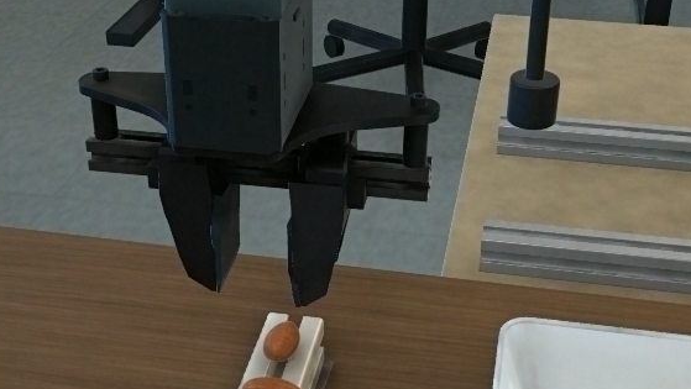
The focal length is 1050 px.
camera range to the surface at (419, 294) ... 16.3 in
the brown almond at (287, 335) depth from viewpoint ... 13.5 in
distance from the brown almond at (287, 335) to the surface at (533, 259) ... 10.0 in
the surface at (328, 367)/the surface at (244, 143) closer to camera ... The surface at (244, 143)
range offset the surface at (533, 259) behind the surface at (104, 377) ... 7.8 in
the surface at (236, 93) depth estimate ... 10.1 in
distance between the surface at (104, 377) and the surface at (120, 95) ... 4.8 in
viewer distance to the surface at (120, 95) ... 11.5 in
